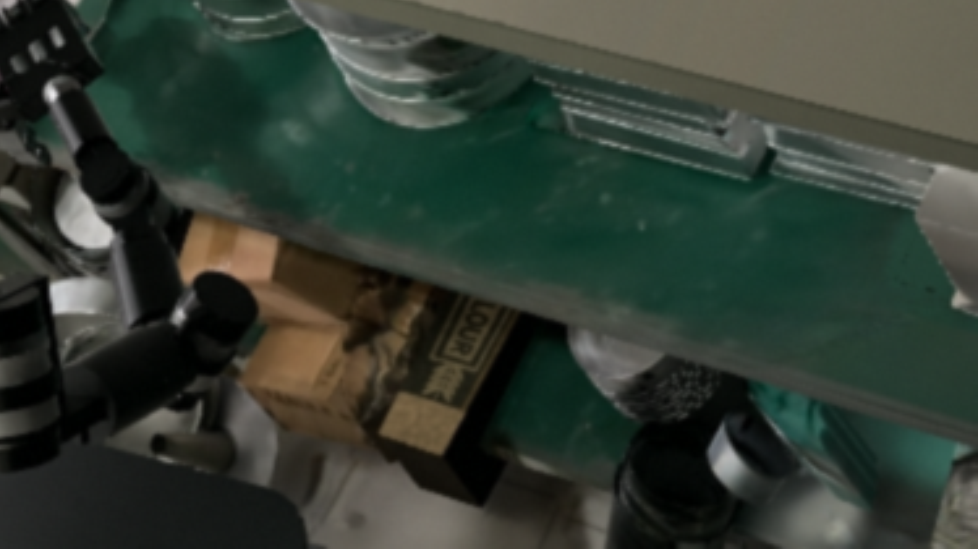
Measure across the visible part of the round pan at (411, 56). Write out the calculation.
Actual size ≈ 17.1 cm
Opposite edges: (337, 55), (488, 59)
Size in pixels = sqrt((488 - 337)^2 + (59 - 55)^2) = 151 px
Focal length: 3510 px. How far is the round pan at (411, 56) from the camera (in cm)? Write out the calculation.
Distance from the camera = focal length * actual size / size in pixels = 3510 * 17.1 / 151 = 397.5 cm
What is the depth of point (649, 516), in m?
4.070
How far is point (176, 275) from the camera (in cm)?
364.2
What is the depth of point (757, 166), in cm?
368.9
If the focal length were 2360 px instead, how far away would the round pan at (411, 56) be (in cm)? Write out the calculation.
Distance from the camera = focal length * actual size / size in pixels = 2360 * 17.1 / 151 = 267.3 cm
